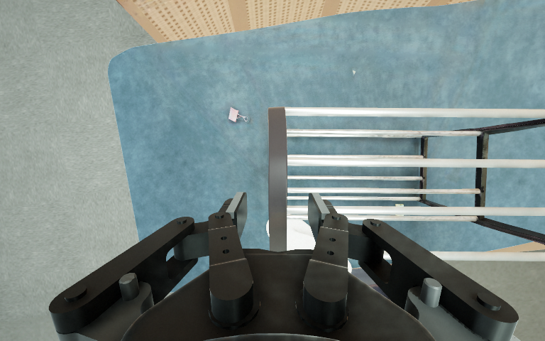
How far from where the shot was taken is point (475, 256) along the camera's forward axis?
0.806ft

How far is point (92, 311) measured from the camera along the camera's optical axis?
6.3 centimetres

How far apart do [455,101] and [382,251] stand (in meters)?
0.720

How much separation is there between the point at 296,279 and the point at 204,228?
0.199ft

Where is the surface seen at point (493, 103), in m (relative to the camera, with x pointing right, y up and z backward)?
(0.631, 0.192, -0.594)

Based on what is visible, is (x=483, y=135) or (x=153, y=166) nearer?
(x=483, y=135)

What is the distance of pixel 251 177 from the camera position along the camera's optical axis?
2.022ft

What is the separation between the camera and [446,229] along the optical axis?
0.613 m

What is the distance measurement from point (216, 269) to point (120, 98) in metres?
0.739

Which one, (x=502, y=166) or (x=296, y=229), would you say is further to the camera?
(x=296, y=229)

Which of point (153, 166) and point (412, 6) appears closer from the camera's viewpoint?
point (153, 166)

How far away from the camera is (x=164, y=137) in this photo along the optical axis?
2.019 ft

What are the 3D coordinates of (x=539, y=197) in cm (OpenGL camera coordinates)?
(77.5, -7.9, -60.4)

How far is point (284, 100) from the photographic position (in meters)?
0.604

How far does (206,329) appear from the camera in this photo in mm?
54

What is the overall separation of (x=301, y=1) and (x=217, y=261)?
1144 mm

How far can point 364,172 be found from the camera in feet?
2.000

